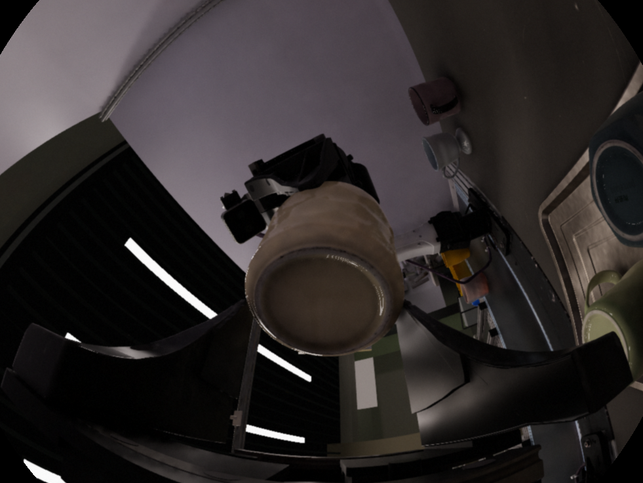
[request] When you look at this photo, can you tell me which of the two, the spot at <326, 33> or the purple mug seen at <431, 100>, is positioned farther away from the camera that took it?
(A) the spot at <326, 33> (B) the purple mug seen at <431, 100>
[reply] A
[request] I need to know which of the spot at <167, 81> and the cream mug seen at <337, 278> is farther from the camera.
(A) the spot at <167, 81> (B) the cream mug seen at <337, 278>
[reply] A
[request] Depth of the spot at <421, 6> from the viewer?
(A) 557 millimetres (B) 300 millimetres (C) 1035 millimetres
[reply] B
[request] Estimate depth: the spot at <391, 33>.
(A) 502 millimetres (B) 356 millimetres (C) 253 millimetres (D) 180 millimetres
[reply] A
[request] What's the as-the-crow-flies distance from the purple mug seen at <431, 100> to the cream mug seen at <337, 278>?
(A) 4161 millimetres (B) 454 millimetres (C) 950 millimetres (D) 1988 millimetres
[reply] B
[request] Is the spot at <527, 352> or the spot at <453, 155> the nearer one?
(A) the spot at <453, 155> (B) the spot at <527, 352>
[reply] B
